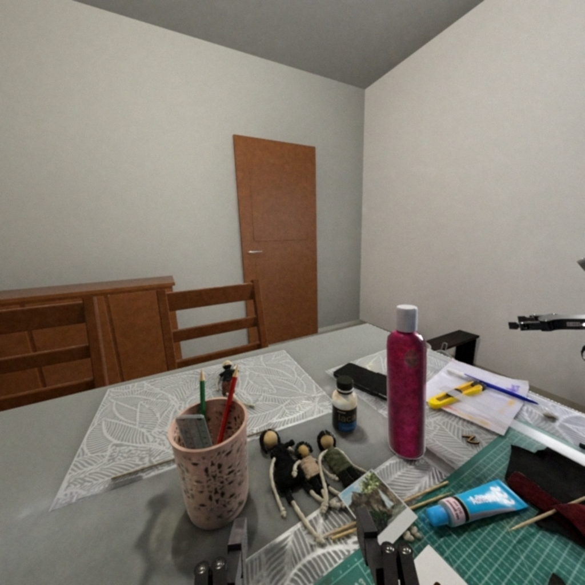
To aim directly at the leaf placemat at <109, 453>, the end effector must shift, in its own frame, down.
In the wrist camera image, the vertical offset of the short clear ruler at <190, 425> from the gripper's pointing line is 13 mm up.
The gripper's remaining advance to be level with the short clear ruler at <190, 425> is 110 mm.
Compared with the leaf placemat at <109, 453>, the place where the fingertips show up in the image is lower.
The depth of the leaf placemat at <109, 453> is 412 mm.
